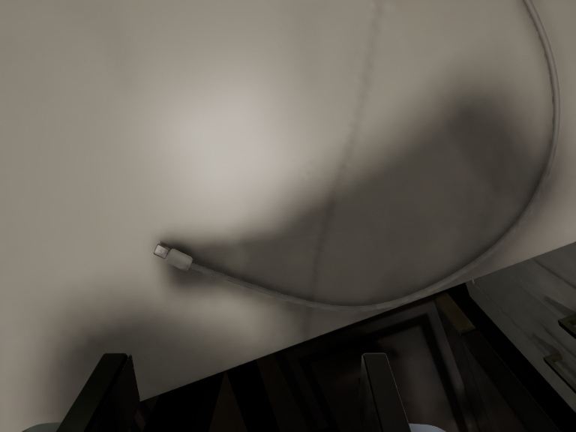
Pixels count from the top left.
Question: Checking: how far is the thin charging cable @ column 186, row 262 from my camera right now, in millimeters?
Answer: roughly 224 millimeters

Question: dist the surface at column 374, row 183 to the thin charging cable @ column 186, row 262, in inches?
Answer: roughly 4.1 inches

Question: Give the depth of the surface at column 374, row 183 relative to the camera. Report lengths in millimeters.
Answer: roughly 218 millimeters

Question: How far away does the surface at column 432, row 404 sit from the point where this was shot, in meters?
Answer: roughly 1.323 meters

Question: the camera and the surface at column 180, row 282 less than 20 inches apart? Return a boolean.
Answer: true

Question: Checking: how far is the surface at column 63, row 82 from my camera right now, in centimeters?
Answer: roughly 20.6 centimeters

